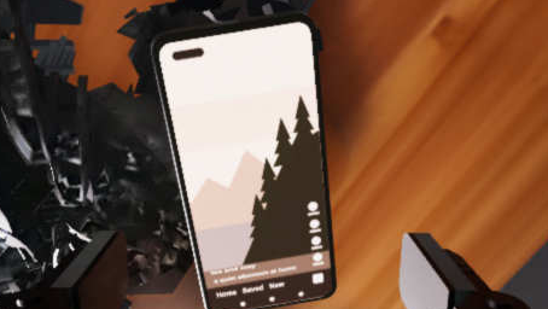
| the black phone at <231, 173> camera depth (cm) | 24.8 |
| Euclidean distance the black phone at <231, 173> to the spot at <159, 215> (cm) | 6.2 |
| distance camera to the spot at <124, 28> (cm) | 22.5 |
